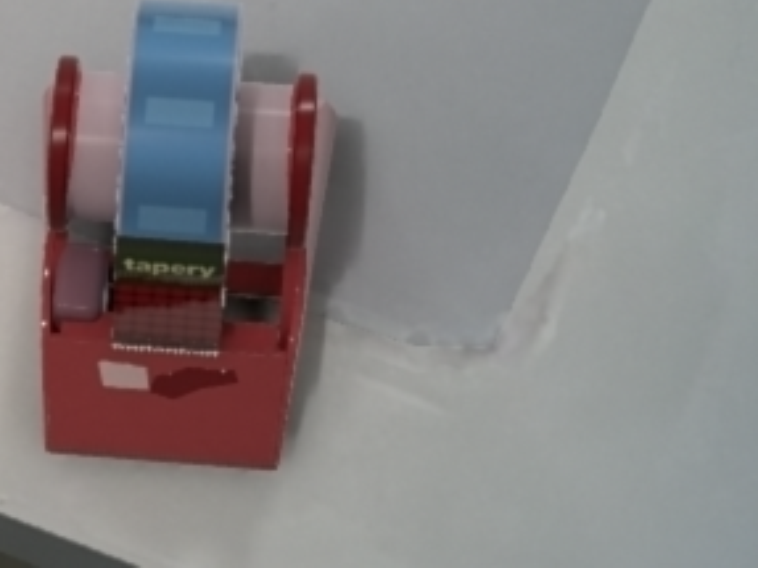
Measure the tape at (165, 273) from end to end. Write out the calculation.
Physical span ≈ 11.5 cm
Edges: (162, 462), (198, 0)
Span in the image = √((198 − 162)² + (462 − 0)²) = 463 px
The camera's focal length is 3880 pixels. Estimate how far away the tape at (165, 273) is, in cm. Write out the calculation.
Distance from the camera = focal length × physical span / span in the image = 3880 × 11.5 / 463 = 96.4 cm
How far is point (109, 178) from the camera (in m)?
0.92
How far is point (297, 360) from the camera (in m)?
0.96
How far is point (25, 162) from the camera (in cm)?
98.5
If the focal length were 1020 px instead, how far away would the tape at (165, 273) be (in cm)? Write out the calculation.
Distance from the camera = focal length × physical span / span in the image = 1020 × 11.5 / 463 = 25.3 cm
